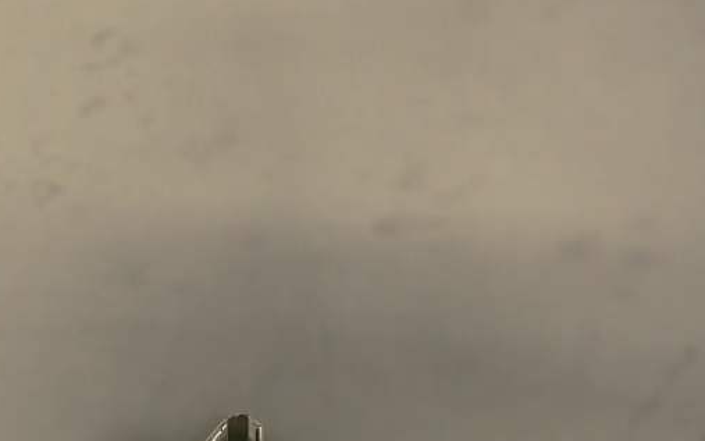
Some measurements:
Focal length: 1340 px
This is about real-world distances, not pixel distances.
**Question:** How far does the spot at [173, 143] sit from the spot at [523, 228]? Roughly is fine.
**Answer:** 4 centimetres

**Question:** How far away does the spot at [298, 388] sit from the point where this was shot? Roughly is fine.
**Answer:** 15 centimetres

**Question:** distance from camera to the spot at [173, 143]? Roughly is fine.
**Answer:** 15 centimetres

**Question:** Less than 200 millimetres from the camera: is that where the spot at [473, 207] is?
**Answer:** yes

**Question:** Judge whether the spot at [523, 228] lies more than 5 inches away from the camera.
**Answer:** yes

